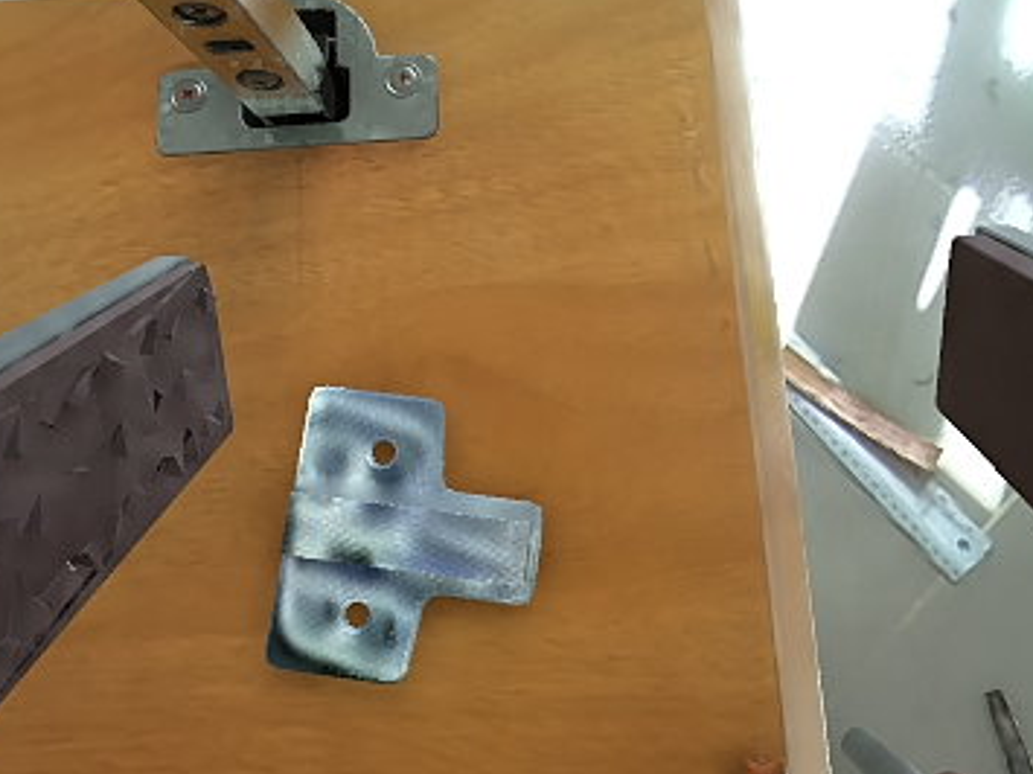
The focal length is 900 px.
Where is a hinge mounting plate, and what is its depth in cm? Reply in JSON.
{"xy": [481, 545], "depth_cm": 17.4}
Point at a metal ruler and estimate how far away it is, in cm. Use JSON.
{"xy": [816, 423], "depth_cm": 65.0}
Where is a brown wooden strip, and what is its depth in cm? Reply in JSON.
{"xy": [874, 429], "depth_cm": 64.6}
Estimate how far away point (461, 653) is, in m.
0.176
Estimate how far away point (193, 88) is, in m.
0.200
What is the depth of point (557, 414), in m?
0.184
